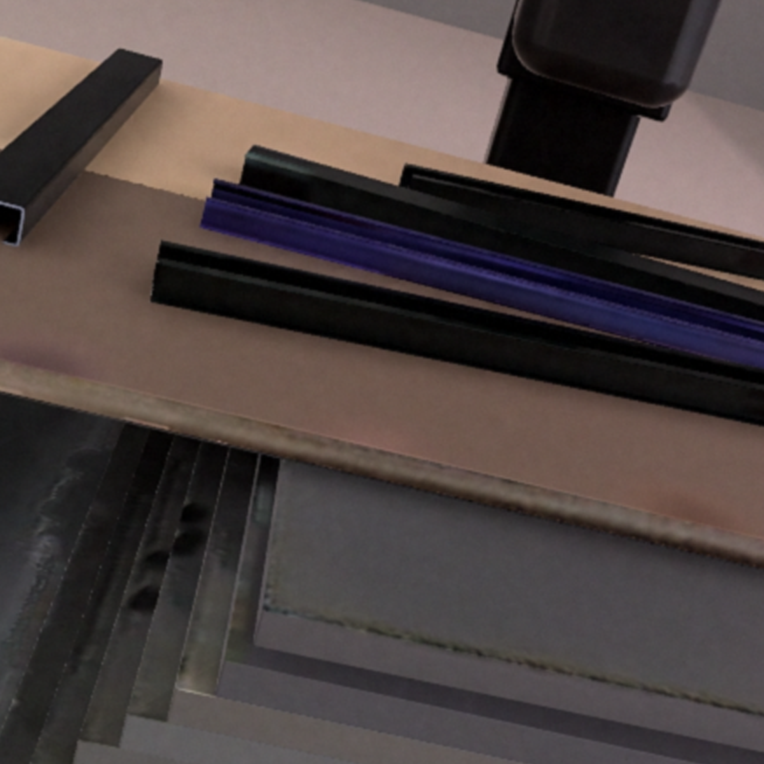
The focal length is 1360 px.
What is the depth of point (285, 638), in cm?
53.8
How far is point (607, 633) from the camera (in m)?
0.585
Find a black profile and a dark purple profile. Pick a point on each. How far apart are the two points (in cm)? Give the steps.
Black profile: pixel (130, 77), depth ≈ 106.0 cm
Dark purple profile: pixel (235, 207), depth ≈ 85.5 cm
Gap in the image plane ≈ 16.6 cm
Depth gap = 106.0 - 85.5 = 20.5 cm
Distance = sqrt(gap in the image plane^2 + depth gap^2) = sqrt(16.6^2 + 20.5^2) = 26.4 cm
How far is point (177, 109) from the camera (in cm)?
110.4
